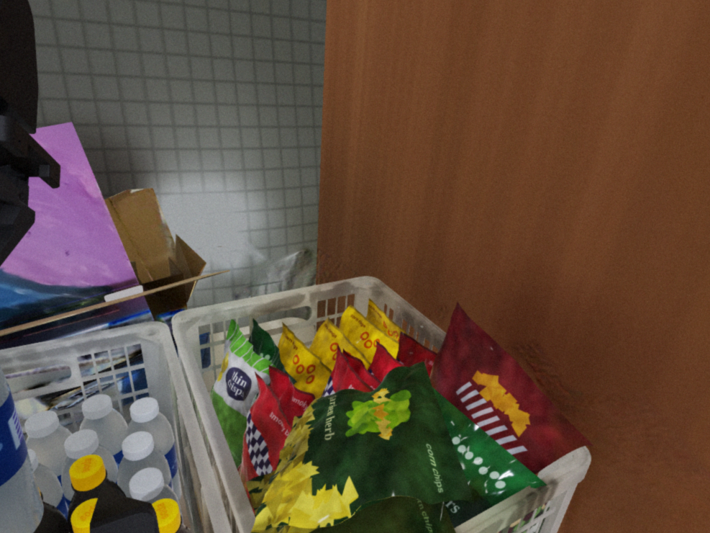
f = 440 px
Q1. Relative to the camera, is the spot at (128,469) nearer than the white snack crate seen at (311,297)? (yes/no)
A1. yes

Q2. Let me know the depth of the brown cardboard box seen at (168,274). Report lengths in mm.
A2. 825

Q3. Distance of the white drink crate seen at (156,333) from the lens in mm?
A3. 537

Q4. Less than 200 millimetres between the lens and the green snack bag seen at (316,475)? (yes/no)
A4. no

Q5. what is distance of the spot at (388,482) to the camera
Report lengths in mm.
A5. 300

